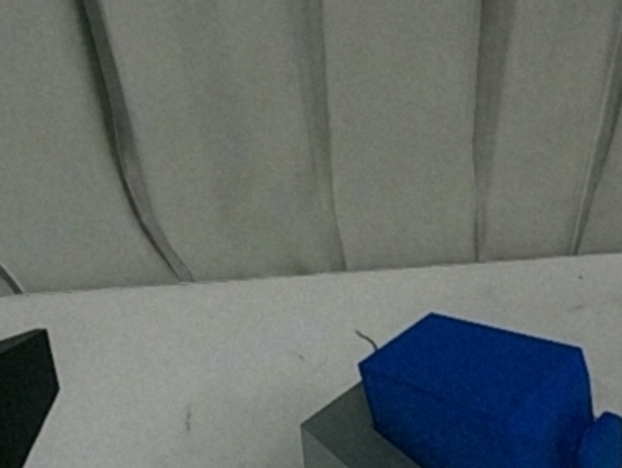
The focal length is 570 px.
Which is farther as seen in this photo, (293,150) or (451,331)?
(293,150)

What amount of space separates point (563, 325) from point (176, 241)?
290 mm

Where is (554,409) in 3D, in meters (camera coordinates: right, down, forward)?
(0.077, 0.055, 0.170)

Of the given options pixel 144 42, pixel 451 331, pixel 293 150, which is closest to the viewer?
pixel 451 331

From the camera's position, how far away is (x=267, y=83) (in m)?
0.39

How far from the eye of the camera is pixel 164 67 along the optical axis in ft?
1.24

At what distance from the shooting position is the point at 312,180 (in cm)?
42.5

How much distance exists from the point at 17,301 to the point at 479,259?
1.195 ft

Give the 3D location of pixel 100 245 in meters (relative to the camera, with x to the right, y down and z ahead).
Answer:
(-0.155, 0.010, 0.443)

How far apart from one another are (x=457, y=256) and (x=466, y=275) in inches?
0.79

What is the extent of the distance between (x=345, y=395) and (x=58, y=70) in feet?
0.91

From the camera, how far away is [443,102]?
1.291 ft

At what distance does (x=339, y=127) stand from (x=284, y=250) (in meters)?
0.11

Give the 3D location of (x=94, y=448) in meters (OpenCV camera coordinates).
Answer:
(-0.122, 0.122, 0.328)

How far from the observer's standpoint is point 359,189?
426mm

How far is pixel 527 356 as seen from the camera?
0.19m

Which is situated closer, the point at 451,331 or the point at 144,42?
the point at 451,331

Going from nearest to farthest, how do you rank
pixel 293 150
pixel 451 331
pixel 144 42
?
pixel 451 331, pixel 144 42, pixel 293 150

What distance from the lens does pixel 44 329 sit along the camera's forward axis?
7.8cm

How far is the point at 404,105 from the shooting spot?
394 mm

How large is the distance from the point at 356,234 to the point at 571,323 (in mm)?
171

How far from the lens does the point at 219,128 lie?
0.41 metres
